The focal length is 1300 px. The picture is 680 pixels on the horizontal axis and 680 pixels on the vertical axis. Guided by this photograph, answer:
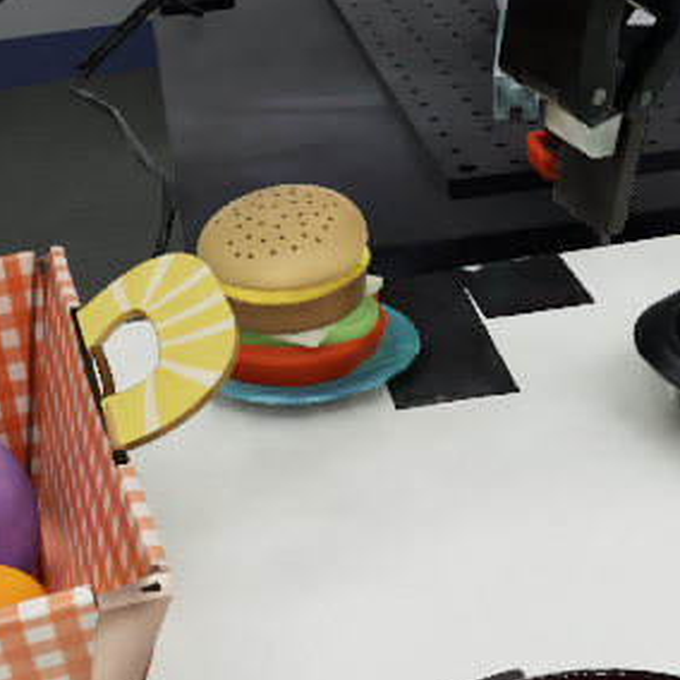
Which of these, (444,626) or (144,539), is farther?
(444,626)

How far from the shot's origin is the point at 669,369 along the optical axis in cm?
45.8

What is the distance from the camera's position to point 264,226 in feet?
1.643

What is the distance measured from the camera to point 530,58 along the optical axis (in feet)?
1.007

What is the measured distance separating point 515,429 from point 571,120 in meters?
0.184

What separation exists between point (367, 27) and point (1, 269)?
0.546m

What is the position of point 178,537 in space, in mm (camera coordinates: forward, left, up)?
(446, 55, -67)

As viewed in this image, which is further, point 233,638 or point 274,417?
point 274,417

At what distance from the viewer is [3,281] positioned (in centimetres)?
41.7

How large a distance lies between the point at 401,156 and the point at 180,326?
404 mm

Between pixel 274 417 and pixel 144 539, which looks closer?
pixel 144 539

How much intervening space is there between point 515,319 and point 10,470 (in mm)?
252

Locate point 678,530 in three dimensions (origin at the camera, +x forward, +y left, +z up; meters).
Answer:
(0.430, -0.111, -0.062)

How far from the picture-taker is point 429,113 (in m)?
0.751

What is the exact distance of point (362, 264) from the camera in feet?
1.679

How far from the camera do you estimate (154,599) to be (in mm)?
277

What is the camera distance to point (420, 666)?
1.265ft

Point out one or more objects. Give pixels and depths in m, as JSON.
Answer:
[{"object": "burger tomato", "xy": [250, 357], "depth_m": 0.507}, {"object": "toy burger", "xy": [278, 221], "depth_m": 0.502}, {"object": "small teal plate", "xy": [379, 367], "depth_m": 0.520}, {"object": "burger patty", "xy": [317, 307], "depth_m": 0.499}]
